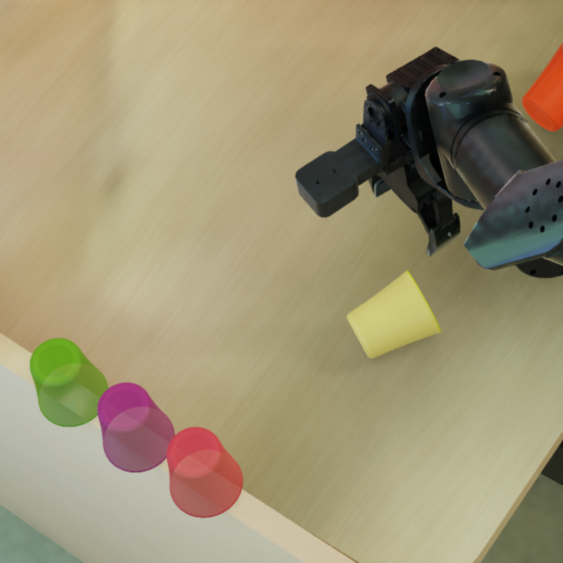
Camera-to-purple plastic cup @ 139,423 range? 1.74 meters
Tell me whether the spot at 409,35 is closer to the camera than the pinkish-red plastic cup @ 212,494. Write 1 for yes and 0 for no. 0
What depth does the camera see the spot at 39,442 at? 2.11 meters
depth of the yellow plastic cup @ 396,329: 1.85 meters
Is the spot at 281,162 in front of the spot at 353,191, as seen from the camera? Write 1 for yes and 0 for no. 0
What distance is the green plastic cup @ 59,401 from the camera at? 1.80 meters
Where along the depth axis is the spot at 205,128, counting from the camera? 2.08 meters
